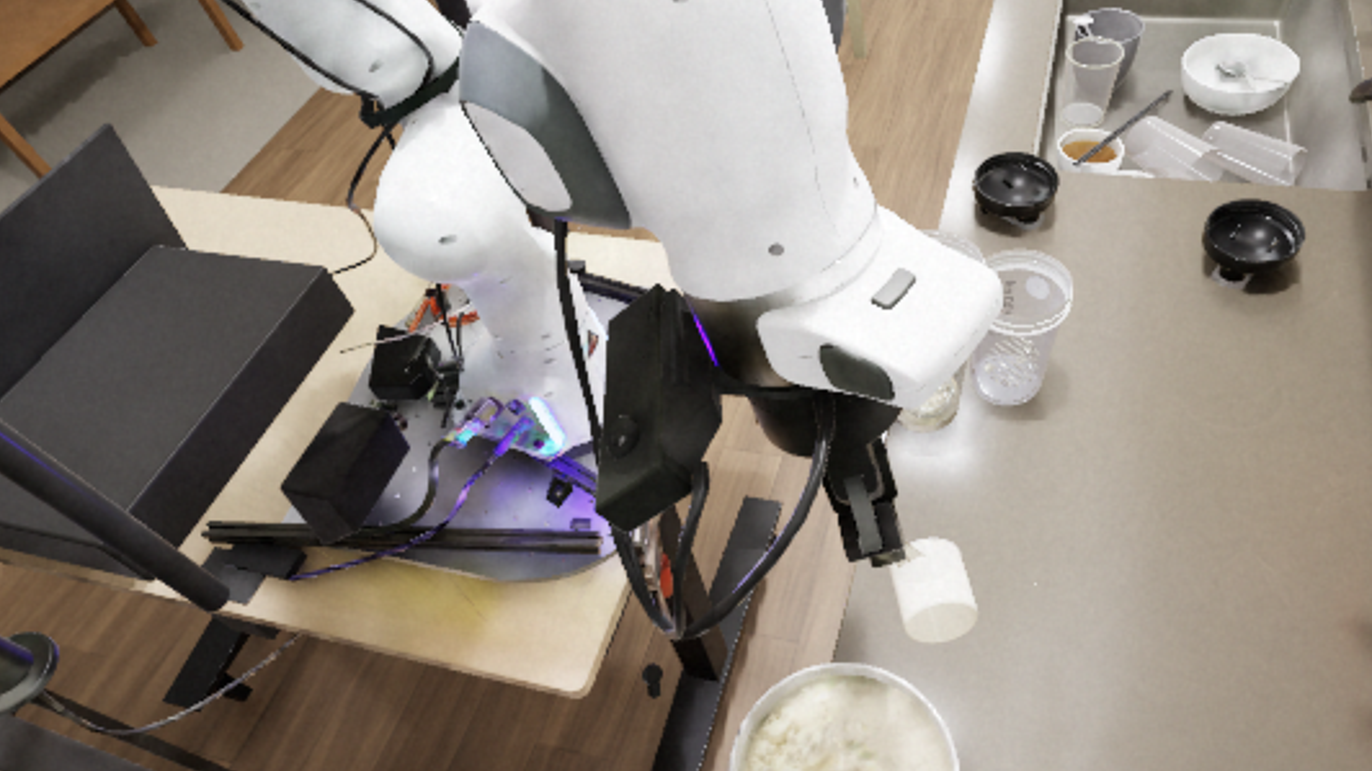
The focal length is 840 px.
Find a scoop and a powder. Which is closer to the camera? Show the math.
Scoop: pixel (929, 612), depth ≈ 49.4 cm
Powder: pixel (857, 743), depth ≈ 61.7 cm
Compare the depths: 49.4 < 61.7
Answer: scoop
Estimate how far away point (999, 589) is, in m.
0.738
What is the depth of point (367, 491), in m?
0.910
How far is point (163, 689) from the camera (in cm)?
182.6
